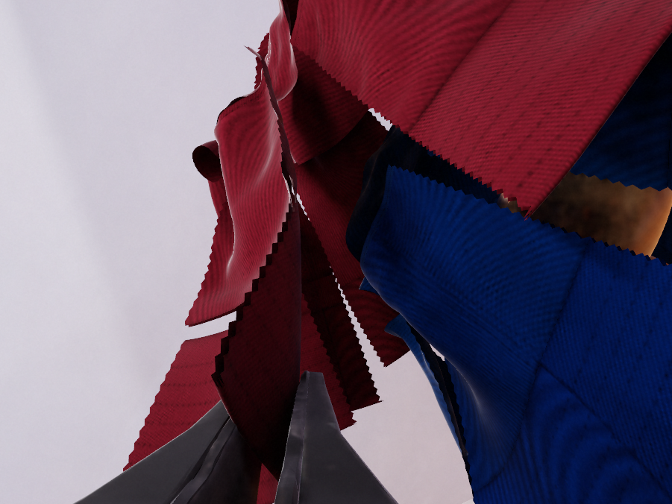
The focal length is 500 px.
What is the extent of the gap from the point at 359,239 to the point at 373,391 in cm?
9.0

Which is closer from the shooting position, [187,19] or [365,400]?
[365,400]

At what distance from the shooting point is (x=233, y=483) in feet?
0.301

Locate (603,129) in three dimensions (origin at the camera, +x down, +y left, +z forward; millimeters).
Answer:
(-33, -72, 133)

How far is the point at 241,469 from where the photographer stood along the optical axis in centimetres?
9.9

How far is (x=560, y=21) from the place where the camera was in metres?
0.118

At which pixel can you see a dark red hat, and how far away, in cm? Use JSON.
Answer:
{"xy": [480, 42], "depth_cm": 13.3}

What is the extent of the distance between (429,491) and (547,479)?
0.408 meters

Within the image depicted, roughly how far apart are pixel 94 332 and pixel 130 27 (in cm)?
28.1

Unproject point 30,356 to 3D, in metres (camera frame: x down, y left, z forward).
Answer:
(0.099, 0.292, 0.494)

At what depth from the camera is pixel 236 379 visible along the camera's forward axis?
3.61 inches

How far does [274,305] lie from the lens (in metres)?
0.106

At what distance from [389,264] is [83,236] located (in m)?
0.384

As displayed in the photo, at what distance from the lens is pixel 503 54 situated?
123 millimetres

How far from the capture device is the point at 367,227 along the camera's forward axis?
22.5cm

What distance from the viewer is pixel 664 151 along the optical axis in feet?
0.400

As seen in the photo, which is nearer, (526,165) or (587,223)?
(526,165)

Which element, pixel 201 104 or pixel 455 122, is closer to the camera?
pixel 455 122
